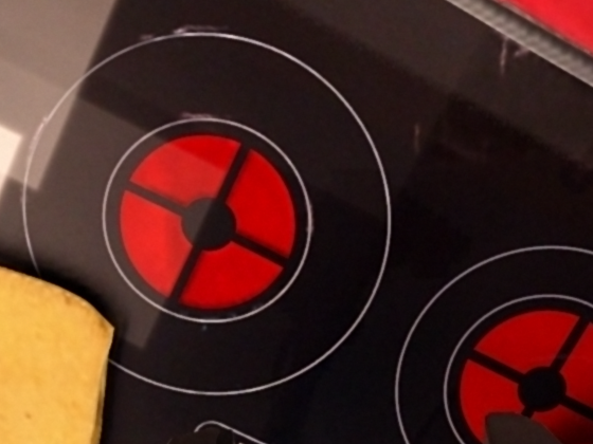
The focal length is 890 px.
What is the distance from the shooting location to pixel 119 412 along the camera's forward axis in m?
0.278

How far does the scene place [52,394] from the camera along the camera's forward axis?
0.880 feet

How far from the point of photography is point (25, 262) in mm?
270

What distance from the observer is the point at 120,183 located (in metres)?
0.264

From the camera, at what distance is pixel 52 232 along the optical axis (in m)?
0.268

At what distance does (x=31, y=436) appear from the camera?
0.271 m

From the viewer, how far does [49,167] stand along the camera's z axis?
0.265 meters

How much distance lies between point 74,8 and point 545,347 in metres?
0.167

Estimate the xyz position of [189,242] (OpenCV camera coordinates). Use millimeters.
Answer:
(-31, 7, 266)

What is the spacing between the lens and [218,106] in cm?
25.8

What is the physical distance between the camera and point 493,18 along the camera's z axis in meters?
0.248

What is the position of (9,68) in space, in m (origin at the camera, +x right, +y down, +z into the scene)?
(-0.080, -0.042, 0.260)

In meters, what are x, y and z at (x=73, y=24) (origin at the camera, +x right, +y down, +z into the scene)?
(-0.061, -0.054, 0.257)
